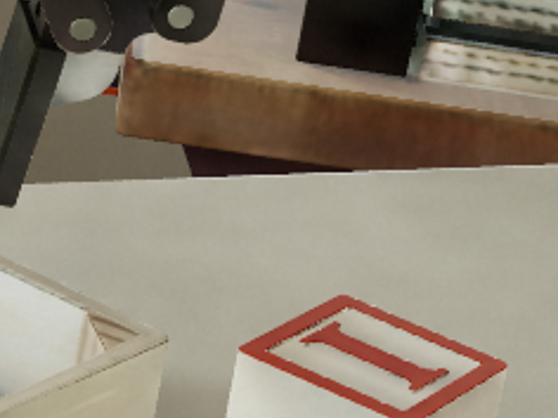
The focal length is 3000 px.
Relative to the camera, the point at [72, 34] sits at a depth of 58.7 centimetres.
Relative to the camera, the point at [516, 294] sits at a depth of 84.2 centimetres.
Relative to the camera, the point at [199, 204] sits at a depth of 86.3 centimetres.
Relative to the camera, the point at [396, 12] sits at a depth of 103.4 centimetres.
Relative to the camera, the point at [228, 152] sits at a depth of 103.8 centimetres.
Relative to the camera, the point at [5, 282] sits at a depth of 65.3 centimetres.
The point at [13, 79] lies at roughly 60.1 centimetres from the camera.
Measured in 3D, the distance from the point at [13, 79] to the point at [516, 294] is 27.4 centimetres.
